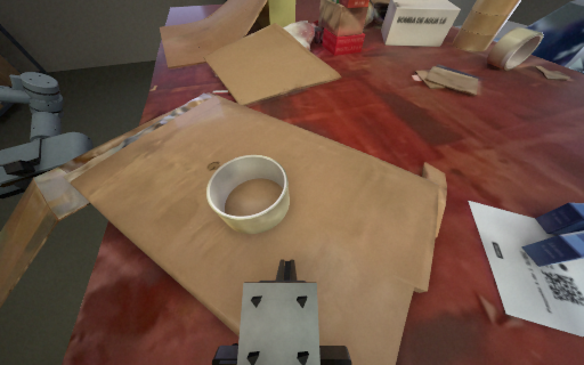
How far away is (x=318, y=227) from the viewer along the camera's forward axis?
0.227 metres

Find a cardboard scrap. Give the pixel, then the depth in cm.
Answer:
[461,83], 48.5 cm

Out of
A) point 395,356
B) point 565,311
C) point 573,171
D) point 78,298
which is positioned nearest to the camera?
point 395,356

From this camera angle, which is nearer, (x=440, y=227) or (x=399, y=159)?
(x=440, y=227)

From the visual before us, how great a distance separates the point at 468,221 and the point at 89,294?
47.6 centimetres

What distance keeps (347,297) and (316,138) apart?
0.246 m

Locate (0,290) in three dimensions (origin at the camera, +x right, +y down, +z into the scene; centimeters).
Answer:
(-40.9, 15.1, 26.1)

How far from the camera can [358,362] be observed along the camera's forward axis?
0.161 m

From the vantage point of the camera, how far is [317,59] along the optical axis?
0.532 metres

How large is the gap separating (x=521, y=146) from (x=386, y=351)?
454 millimetres

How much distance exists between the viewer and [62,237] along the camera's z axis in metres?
1.263

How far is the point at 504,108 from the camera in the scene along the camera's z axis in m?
0.430

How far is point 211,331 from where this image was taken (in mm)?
186

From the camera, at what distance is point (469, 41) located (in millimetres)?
636

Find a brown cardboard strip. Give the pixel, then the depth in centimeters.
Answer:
(29, 234), 26.8 centimeters

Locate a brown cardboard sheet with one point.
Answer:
(284, 63)

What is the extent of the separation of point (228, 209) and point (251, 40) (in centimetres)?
55.5

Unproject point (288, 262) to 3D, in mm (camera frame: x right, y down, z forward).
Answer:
(-4, 73, 169)

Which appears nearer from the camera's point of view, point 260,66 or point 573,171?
point 573,171

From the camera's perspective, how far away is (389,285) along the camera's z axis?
195mm

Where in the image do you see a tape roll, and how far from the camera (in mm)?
(220,185), 229 mm
